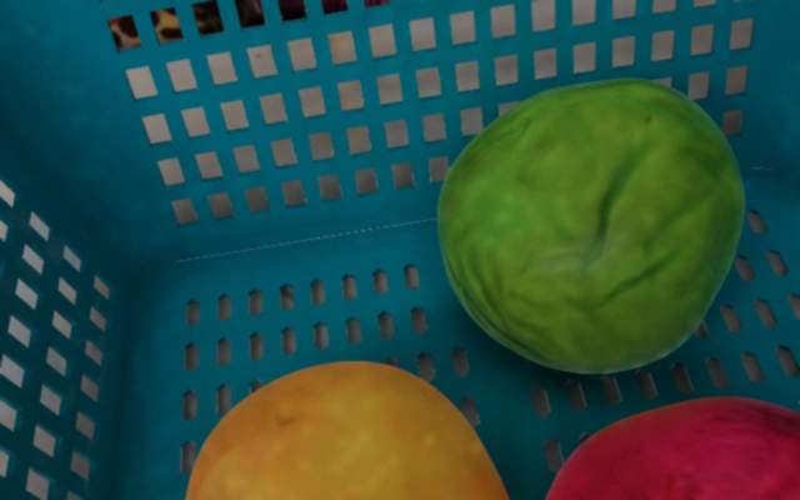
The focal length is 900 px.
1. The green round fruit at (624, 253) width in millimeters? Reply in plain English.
Approximately 68 millimeters.
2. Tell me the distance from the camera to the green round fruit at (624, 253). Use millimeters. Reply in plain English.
The depth is 185 millimeters.
